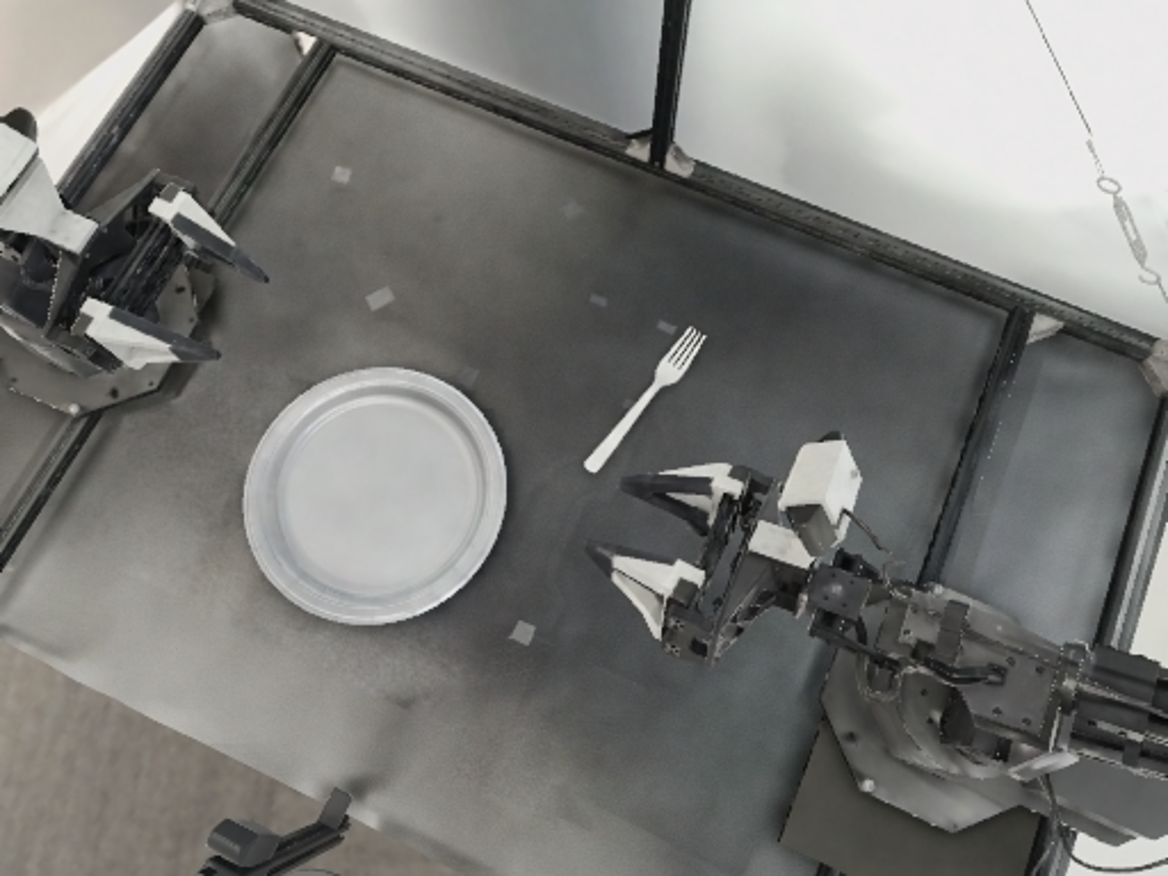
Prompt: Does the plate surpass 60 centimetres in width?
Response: Nope

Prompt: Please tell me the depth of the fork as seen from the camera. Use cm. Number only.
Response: 93.8

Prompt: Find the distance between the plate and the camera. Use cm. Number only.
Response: 92.3

